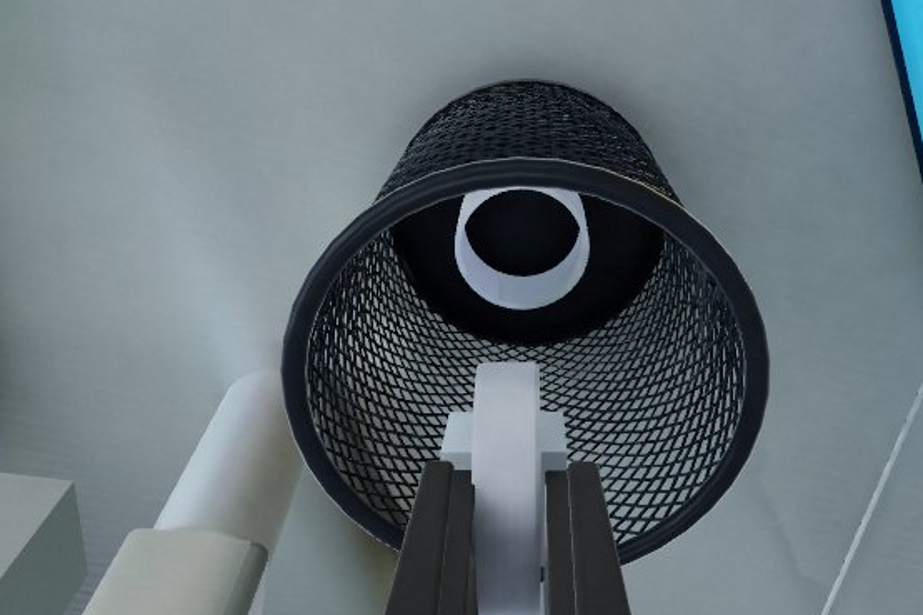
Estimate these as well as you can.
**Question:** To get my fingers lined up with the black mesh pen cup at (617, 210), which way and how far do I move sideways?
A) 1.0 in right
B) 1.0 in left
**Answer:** A)

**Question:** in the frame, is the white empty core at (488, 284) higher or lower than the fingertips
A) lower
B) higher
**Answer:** B)

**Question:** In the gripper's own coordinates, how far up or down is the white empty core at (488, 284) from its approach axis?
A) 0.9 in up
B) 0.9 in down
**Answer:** B)

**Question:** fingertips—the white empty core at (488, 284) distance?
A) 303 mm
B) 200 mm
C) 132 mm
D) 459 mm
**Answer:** C)

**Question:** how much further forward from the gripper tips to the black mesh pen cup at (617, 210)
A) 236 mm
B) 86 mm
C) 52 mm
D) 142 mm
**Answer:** D)

